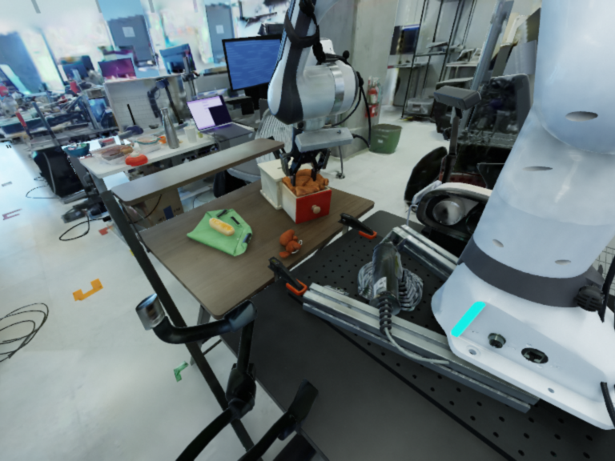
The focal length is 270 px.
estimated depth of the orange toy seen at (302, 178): 81 centimetres.
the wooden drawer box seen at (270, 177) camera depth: 84 centimetres.
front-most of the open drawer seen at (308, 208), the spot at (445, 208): The spot at (445, 208).
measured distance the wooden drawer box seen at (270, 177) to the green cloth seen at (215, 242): 27 centimetres.
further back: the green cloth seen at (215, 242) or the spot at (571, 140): The green cloth seen at (215, 242).
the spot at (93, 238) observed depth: 183 centimetres.
